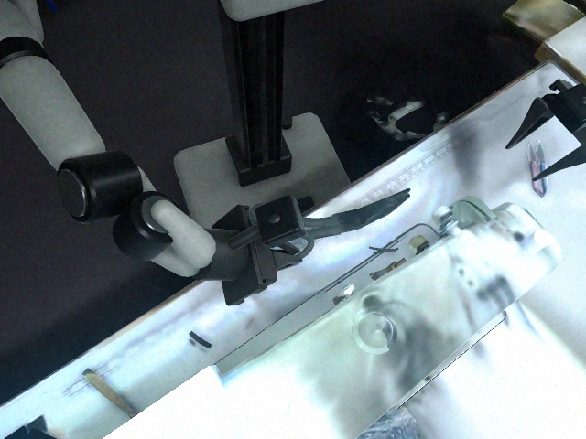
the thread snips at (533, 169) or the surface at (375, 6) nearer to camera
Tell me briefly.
Closer: the thread snips at (533, 169)
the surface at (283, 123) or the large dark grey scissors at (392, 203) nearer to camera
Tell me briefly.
Closer: the large dark grey scissors at (392, 203)
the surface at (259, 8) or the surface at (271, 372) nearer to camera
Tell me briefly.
Closer: the surface at (271, 372)
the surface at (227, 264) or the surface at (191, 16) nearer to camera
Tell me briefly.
Closer: the surface at (227, 264)
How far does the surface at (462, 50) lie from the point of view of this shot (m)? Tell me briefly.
1.803 m from the camera.
